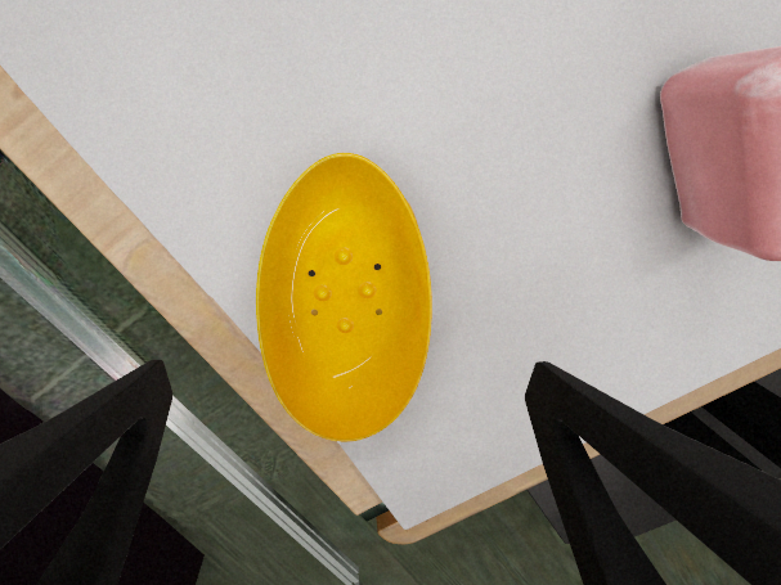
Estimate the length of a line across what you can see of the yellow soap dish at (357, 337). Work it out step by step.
Real size ≈ 7.2 cm
Edges: (256, 297), (431, 297)
Size in the image = 431 - 256 = 175 px
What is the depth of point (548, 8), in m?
0.174
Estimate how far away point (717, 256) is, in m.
0.214
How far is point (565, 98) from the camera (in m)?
0.187
